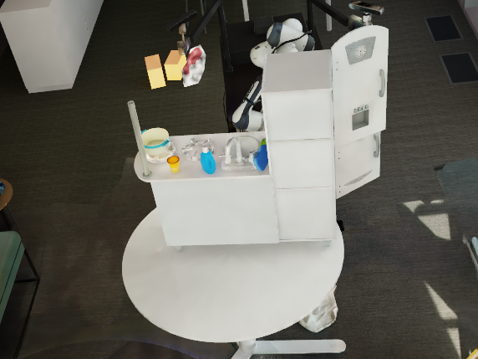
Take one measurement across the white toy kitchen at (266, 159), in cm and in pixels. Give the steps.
Real size ≈ 104.6 cm
Edges: (153, 192), (385, 125)
Size in pixels = √((385 - 153)² + (192 - 125)²) = 241 px
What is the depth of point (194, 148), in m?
2.921
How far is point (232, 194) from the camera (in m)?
2.806
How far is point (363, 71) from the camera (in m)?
2.740
